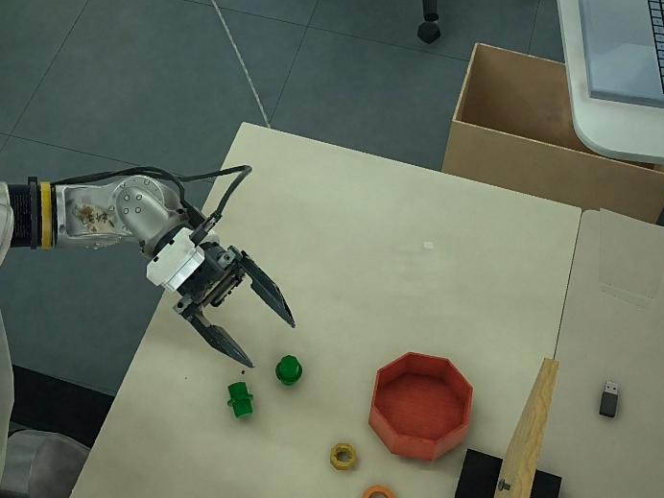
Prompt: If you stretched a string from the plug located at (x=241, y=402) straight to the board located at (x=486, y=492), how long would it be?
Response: I'd say 241 millimetres.

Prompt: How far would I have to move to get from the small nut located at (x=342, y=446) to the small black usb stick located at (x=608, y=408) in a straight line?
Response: Around 265 millimetres.

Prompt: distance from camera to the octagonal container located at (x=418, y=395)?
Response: It's about 1075 millimetres away.

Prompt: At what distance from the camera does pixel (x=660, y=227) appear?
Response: That's 1220 millimetres.

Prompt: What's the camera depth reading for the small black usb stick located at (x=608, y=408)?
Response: 1075 millimetres.

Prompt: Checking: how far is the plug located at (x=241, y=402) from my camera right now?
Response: Looks like 1042 millimetres.

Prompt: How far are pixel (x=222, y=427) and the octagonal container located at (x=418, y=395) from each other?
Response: Somewhere around 193 millimetres.

